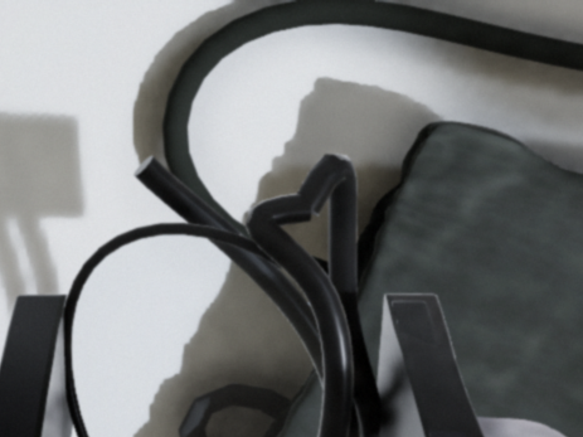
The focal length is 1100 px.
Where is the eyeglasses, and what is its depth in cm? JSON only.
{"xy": [237, 433], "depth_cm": 14.6}
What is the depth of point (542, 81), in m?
0.205
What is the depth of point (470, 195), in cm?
19.4
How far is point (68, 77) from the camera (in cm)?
20.6
